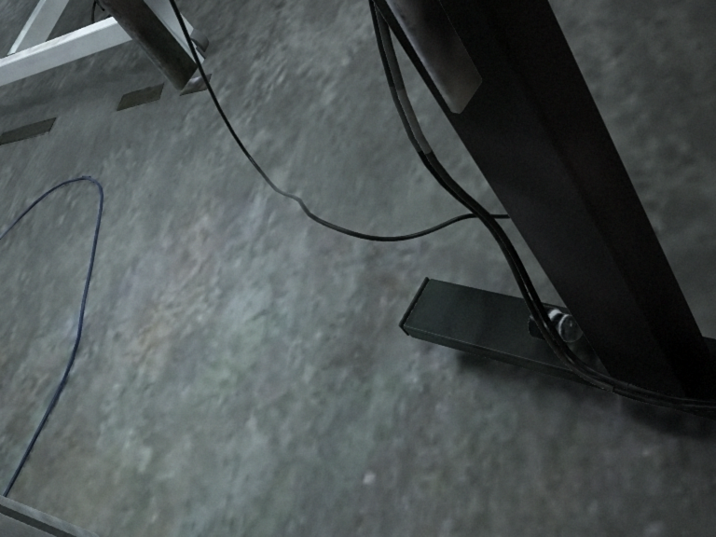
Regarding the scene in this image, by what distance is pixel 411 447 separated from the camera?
1.005 metres

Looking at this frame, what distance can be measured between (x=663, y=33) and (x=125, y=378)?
911 mm

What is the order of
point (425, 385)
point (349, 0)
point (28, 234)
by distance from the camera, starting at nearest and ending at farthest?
point (425, 385) → point (349, 0) → point (28, 234)

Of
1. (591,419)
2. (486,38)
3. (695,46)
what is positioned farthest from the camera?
(695,46)

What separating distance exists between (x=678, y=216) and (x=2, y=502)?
81.9cm

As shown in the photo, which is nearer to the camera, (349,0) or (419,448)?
(419,448)

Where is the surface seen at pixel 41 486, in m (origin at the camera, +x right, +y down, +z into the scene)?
(-0.464, 0.319, 1.304)

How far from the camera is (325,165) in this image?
4.584ft

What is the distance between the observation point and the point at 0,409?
1473mm

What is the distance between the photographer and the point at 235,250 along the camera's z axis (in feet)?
4.565

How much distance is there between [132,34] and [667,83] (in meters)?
0.838

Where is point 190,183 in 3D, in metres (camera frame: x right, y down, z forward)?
(-0.296, -0.151, 1.574)

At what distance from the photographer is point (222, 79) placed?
1.733 metres

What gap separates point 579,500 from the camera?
868 millimetres

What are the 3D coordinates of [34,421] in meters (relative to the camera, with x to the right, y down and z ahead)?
(-0.509, 0.242, 1.404)

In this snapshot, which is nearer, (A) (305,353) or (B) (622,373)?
(B) (622,373)

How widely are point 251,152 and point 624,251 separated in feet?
3.236

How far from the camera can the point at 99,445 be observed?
4.232 feet

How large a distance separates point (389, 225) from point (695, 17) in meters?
0.486

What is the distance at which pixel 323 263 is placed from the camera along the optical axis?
126.5cm

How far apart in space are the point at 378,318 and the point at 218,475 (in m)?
0.286

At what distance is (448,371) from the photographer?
1040mm
